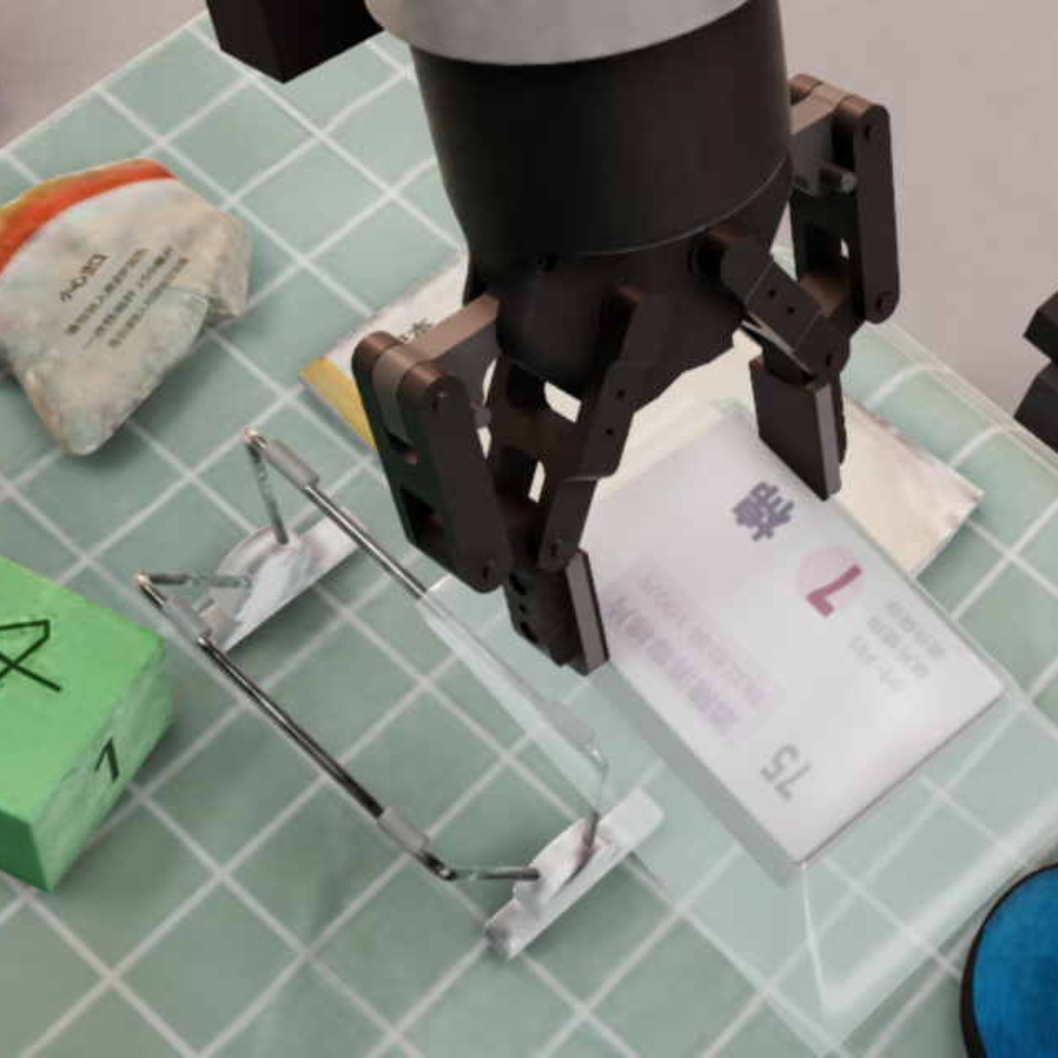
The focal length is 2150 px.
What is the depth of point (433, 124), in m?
0.432
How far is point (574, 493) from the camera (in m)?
0.474
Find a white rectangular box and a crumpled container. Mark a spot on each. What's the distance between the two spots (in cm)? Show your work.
White rectangular box: at (721, 604), depth ~ 52.4 cm
Crumpled container: at (141, 250), depth ~ 76.9 cm
Offset across the image ~ 23.1 cm
Depth offset = 76.9 - 52.4 = 24.5 cm
Straight-line distance = sqrt(offset across the image**2 + depth offset**2) = sqrt(23.1**2 + 24.5**2) = 33.7 cm
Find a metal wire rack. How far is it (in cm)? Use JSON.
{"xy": [539, 901], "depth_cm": 67.0}
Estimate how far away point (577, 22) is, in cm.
38.6
